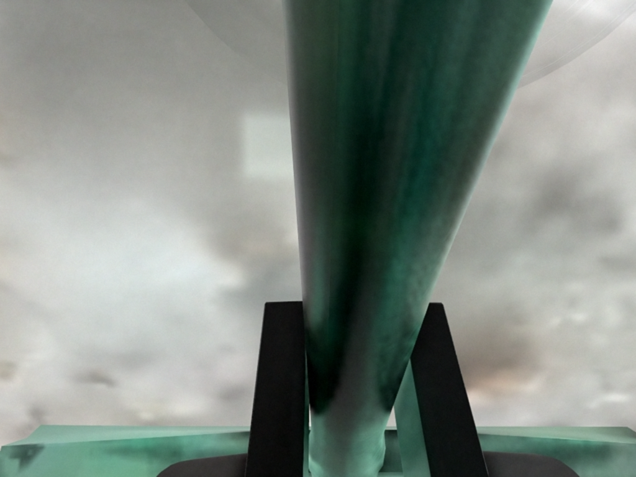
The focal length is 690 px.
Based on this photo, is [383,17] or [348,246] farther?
[348,246]

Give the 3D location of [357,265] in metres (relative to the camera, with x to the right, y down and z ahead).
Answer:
(0.004, 0.003, 0.064)

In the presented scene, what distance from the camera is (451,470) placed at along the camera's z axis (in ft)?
0.264

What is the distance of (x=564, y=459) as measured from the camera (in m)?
0.153

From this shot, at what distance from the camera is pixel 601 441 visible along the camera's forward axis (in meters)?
0.157

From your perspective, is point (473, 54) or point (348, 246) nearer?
point (473, 54)

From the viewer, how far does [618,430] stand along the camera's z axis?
0.179m

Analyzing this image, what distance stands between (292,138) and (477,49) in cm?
2.1

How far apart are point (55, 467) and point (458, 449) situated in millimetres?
106

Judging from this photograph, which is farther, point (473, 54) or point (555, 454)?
point (555, 454)

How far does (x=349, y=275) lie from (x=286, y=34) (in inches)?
1.01

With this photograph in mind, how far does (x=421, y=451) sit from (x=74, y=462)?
0.097 m

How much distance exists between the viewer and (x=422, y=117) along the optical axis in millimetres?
46

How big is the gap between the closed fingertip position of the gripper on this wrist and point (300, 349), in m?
0.017

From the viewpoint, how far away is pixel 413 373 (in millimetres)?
94

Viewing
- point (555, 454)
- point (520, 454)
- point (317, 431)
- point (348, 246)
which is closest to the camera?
point (348, 246)

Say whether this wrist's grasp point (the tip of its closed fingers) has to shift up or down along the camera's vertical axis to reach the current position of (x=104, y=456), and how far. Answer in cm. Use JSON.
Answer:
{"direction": "down", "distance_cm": 2.9}

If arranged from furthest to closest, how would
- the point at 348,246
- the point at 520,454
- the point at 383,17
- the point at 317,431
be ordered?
the point at 317,431 > the point at 520,454 > the point at 348,246 > the point at 383,17

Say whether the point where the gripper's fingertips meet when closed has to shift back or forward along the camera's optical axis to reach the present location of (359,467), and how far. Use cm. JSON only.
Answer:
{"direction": "forward", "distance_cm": 1.9}

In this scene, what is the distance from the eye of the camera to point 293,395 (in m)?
0.091

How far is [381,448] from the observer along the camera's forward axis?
13.5 centimetres

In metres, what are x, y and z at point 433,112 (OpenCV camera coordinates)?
(0.008, -0.008, 0.046)

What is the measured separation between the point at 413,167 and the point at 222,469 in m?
0.052

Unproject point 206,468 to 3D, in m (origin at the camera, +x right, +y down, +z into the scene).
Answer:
(-0.014, 0.028, 0.085)

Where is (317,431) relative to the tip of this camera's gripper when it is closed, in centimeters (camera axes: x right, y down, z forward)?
(-0.6, 1.5, 0.6)

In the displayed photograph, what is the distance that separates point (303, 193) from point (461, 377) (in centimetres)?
4.5

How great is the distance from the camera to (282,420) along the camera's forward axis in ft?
0.288
